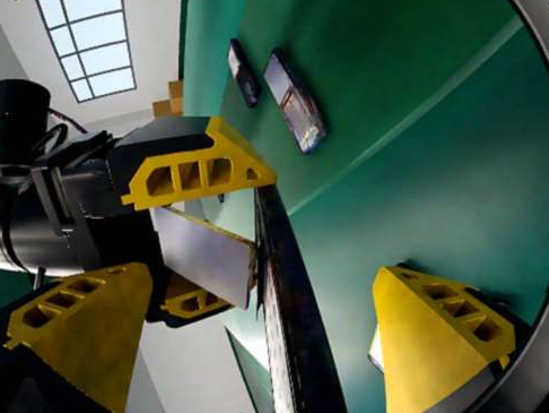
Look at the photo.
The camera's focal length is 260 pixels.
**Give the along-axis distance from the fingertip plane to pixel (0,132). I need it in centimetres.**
3 centimetres

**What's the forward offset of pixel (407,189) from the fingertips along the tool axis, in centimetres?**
7 centimetres

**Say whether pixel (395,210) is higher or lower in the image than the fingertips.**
higher

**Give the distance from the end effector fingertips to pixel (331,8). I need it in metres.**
0.21 metres

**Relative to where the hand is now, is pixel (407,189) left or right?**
right

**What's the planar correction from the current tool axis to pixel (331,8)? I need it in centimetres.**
5 centimetres right and 13 centimetres up

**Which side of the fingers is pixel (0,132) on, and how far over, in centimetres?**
16 centimetres left

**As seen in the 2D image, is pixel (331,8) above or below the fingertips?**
above

